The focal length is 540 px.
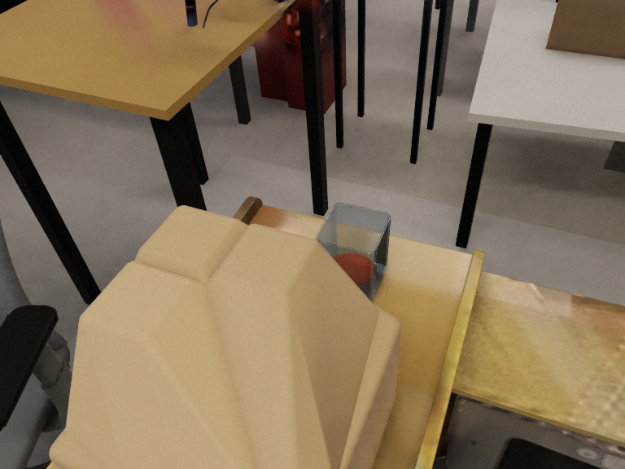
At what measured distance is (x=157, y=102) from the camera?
1.01 meters

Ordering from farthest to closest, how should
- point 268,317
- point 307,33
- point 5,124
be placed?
point 307,33
point 5,124
point 268,317

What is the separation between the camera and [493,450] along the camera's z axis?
0.54 m

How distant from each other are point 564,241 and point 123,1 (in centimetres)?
164.7

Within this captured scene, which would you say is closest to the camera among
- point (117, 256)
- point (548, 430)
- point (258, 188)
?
point (548, 430)

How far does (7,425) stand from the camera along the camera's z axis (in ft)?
3.42

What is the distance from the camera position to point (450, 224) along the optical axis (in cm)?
205.5

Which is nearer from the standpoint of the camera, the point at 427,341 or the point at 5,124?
the point at 427,341

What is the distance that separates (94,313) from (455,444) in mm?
410

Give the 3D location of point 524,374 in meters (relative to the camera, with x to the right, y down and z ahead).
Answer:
(0.199, 0.132, 0.502)

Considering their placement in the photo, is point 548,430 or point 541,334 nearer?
point 548,430

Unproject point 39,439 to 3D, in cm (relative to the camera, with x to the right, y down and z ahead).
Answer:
(-78.0, 58.5, 153.0)

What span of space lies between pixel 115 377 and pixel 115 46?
106.5cm

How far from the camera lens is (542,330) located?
53.6 cm

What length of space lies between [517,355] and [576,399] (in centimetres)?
6.1

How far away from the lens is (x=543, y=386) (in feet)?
1.62

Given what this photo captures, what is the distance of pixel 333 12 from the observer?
201.5 cm

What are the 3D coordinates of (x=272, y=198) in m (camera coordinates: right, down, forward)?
(-0.167, -0.150, 2.224)

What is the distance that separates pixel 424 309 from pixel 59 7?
1.32m

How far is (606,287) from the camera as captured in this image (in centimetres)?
179.7

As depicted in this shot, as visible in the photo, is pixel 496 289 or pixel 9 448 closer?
pixel 496 289

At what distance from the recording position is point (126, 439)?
1.027 feet

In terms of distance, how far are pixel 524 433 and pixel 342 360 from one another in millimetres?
259
